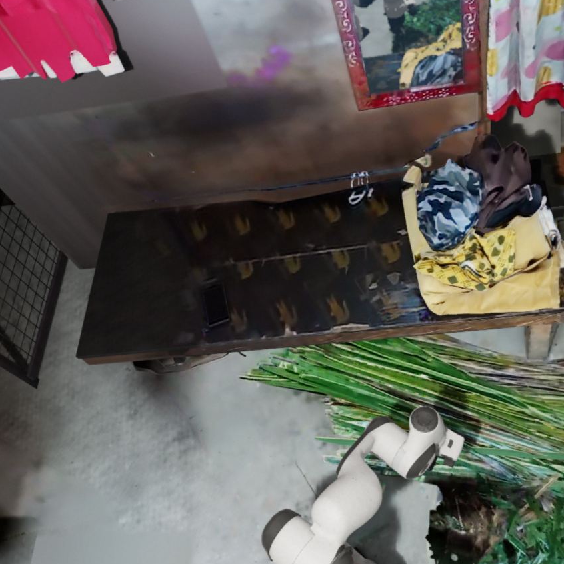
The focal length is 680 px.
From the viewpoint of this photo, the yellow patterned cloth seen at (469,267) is 6.1 ft away.
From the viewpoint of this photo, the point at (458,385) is 7.4 ft away.
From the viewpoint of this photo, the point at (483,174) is 6.2 ft away.
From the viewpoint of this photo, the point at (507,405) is 7.2 ft away.
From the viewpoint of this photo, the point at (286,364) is 8.0 ft away.
